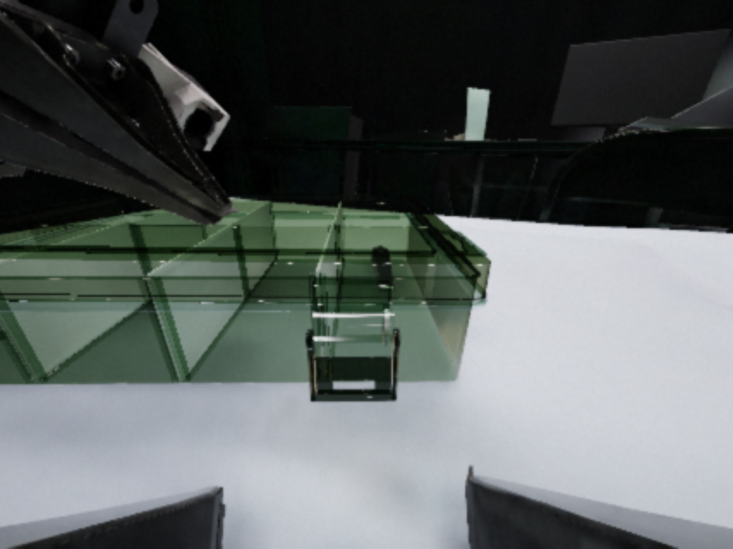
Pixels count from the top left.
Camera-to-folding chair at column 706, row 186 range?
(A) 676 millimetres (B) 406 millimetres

A

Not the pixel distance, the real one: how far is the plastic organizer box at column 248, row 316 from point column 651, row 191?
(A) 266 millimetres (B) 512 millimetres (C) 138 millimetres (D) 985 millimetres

D

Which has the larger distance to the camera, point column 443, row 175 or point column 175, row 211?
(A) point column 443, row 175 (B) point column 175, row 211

A

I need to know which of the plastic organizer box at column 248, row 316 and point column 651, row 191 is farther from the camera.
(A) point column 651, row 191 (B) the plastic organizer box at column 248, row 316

A

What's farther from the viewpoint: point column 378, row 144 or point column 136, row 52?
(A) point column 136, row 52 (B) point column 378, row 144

B

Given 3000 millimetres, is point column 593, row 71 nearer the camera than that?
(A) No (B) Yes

B

